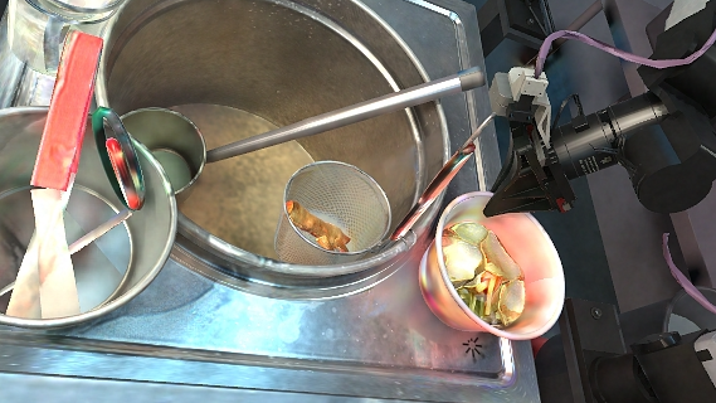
**Question:** Guess how far the spot at (116,105) is from the lens. Answer in a sentence.
**Answer:** Relative to the camera, the spot at (116,105) sits at a depth of 73.5 cm.

**Question:** From where this photo was taken, how far away is the long ladle at (181,142)? Answer in a sentence.
**Answer:** The scene depth at the long ladle at (181,142) is 82.7 cm.

**Question:** How far into the scene is the mesh strainer basket at (317,185), counting from the camera? Answer in a sentence.
**Answer:** Relative to the camera, the mesh strainer basket at (317,185) sits at a depth of 73.8 cm.

**Question:** Can you measure the food at (510,306) to the mesh strainer basket at (317,185)? Answer in a sentence.
**Answer:** As the crow flies, the food at (510,306) to the mesh strainer basket at (317,185) is 28.5 cm.

**Question:** Tell which is farther away: the food at (510,306) or the spot at (146,193). Answer in a sentence.
**Answer:** Of the food at (510,306) and the spot at (146,193), the more remote from the camera is the food at (510,306).

**Question:** Estimate the distance between the camera and the spot at (186,87). Answer in a sentence.
**Answer:** From where the picture was taken, the spot at (186,87) is about 87.4 cm away.

